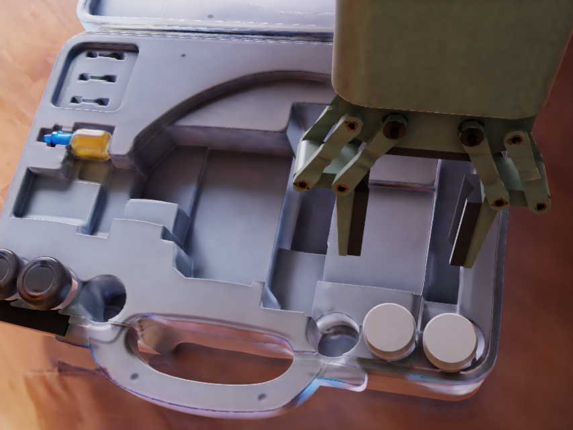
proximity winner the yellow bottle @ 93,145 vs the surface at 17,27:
the yellow bottle @ 93,145
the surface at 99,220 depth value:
56.8 centimeters
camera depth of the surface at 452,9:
29.1 centimeters
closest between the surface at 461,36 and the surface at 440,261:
the surface at 461,36
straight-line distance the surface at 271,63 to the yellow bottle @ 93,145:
15.1 centimeters
